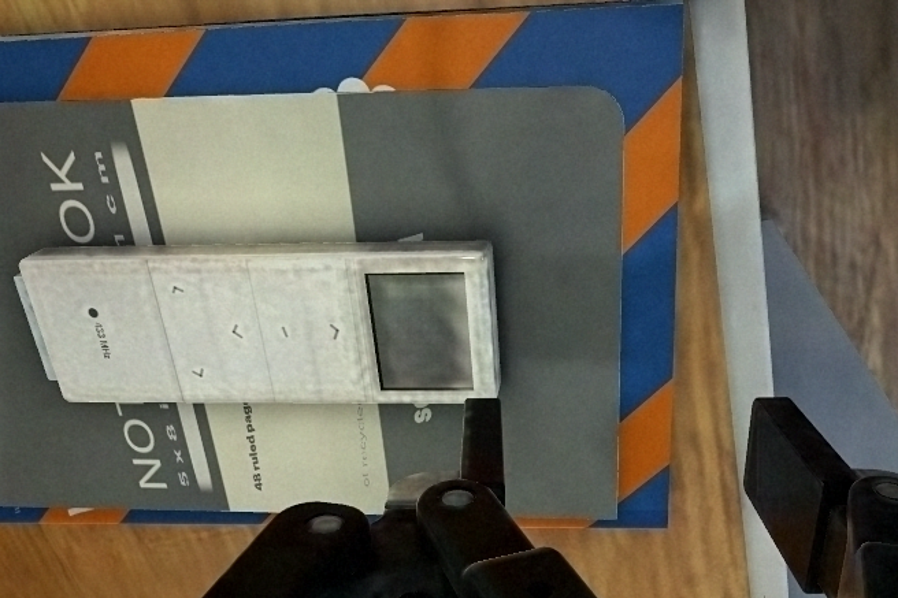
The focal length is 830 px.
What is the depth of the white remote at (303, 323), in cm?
23.6
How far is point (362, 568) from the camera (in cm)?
11.4
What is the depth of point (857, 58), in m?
0.90
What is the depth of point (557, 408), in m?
0.25
